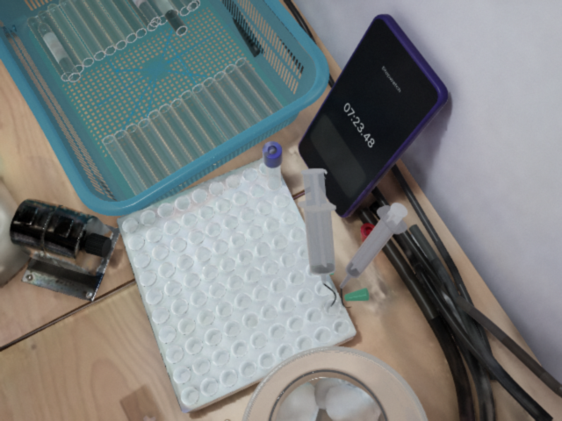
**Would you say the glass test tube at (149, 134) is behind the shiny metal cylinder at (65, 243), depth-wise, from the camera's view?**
Yes.

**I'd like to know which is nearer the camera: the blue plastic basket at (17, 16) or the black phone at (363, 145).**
The black phone.

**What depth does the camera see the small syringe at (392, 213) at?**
352 mm.

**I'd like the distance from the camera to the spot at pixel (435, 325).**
454 mm.

